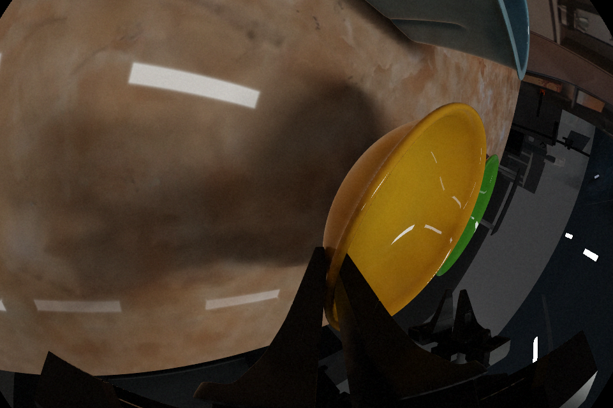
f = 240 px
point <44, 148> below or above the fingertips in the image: above
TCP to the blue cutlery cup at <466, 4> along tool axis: 48 millimeters
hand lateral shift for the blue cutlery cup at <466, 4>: 72 millimeters to the right
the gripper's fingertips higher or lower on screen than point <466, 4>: lower
